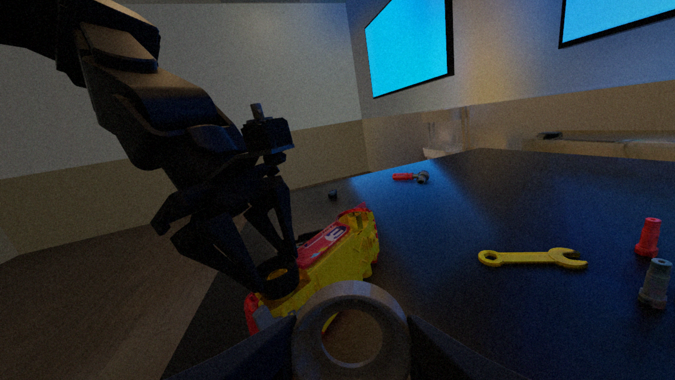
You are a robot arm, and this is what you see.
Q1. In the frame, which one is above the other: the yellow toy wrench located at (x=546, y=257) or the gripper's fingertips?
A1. In the frame, the yellow toy wrench located at (x=546, y=257) is above the gripper's fingertips.

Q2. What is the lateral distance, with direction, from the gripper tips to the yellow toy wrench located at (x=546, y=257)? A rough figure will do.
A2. To line the gripper up with the yellow toy wrench, it needs to move 11 inches right.

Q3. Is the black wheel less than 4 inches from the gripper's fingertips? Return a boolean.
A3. False

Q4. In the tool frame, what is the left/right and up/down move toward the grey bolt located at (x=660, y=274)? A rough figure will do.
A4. The sideways and vertical offset from the gripper's axis to the grey bolt located at (x=660, y=274) is 12 inches right and 2 inches down.

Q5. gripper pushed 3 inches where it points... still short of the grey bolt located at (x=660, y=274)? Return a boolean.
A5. True

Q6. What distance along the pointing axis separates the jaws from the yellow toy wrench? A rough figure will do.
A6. Only counting the approach direction, the yellow toy wrench is forward of the fingertip plane by 10 inches.

